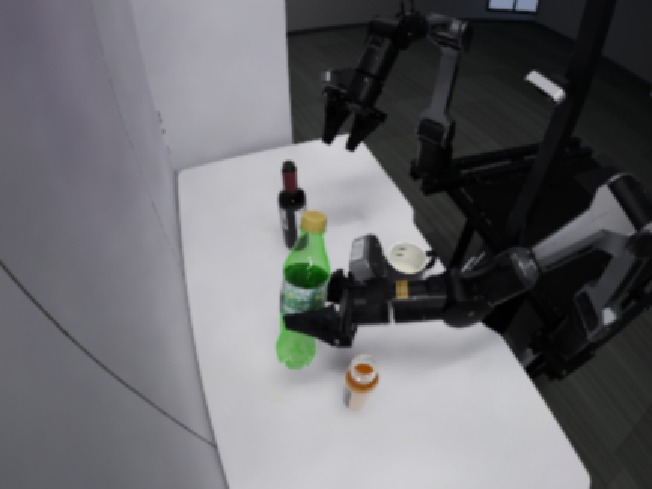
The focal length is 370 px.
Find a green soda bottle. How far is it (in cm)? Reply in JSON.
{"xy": [310, 277], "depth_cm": 43.6}
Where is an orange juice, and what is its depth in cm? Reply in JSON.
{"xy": [357, 397], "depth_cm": 50.7}
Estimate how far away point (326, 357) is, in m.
0.659
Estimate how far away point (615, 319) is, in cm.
46.9
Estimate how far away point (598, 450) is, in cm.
99.1
